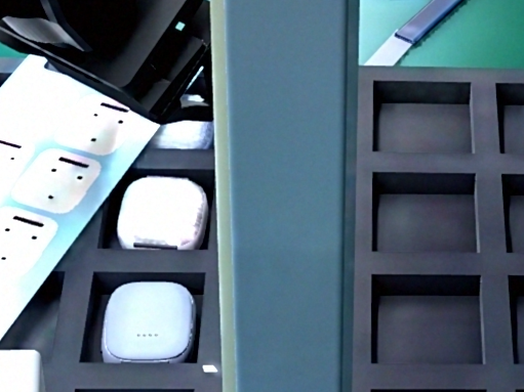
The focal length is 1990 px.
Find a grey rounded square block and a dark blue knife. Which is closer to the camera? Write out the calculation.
Grey rounded square block: at (152, 319), depth ≈ 98.0 cm
Dark blue knife: at (446, 0), depth ≈ 126.7 cm
Compare the depths: 98.0 < 126.7
Closer: grey rounded square block
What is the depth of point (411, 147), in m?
1.12
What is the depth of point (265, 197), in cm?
59.8
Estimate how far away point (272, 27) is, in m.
0.56
